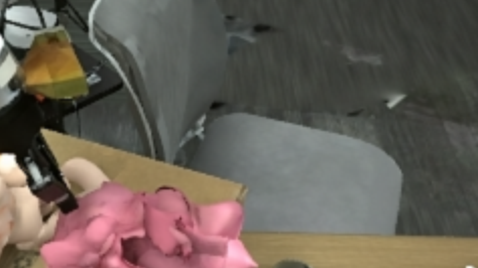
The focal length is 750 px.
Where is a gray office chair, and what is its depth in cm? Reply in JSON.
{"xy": [170, 67], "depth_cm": 151.6}
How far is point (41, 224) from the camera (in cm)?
103.1
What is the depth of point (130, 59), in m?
1.379
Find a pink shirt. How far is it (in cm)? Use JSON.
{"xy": [140, 226], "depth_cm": 89.5}
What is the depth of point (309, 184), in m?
1.750
